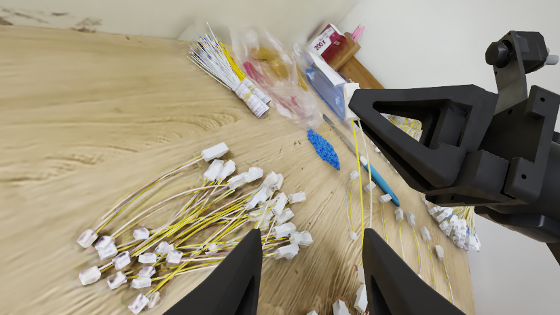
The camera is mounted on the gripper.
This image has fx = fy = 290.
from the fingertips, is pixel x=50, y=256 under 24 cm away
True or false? True
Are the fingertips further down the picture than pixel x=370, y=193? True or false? True
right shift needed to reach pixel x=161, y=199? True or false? False
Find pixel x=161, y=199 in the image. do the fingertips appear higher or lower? Lower
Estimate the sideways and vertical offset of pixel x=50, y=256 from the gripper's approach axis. Left by 15.3 cm, down by 5.7 cm
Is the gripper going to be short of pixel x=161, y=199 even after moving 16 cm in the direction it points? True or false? False
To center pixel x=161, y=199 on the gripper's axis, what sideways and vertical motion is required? Left by 12.4 cm, down by 7.0 cm
